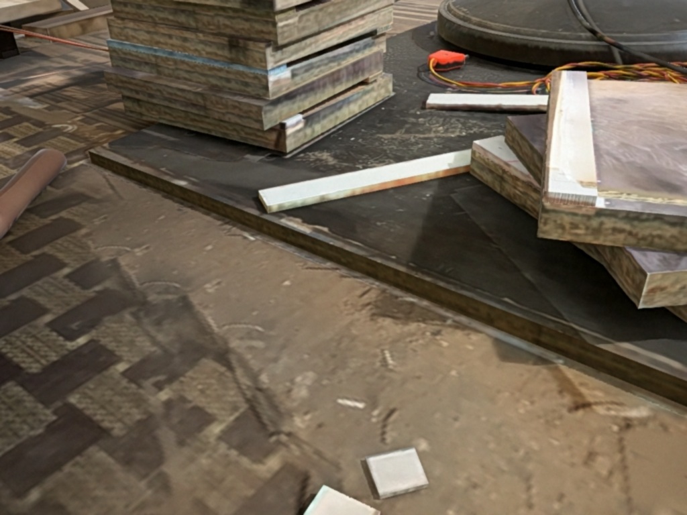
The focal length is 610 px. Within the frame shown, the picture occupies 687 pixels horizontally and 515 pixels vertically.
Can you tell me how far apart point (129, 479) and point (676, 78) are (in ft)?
2.147

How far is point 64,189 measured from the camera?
524 millimetres

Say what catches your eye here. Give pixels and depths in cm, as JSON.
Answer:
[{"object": "white wooden strip", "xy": [411, 168], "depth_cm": 48.9}, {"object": "small white chip", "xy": [409, 474], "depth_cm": 26.7}, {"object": "tangled extension cord", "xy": [669, 76], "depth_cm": 63.1}]

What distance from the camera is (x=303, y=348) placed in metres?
0.343

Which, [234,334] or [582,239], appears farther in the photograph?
[234,334]

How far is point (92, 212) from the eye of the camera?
48.7cm

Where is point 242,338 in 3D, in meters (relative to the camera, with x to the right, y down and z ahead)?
(-0.058, 0.047, 0.352)

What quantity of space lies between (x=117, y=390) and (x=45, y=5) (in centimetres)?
76.1

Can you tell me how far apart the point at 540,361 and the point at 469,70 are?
48.7 centimetres

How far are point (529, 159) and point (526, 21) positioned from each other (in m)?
0.373

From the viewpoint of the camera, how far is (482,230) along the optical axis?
1.370ft

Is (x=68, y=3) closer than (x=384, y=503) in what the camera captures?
No

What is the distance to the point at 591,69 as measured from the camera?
68.1 cm

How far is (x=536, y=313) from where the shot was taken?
0.340 meters

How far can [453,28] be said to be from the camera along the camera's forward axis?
0.784 m

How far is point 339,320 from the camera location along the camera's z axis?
0.363m

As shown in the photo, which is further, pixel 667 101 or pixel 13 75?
pixel 13 75

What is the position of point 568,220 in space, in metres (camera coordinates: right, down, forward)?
(0.114, -0.019, 0.308)
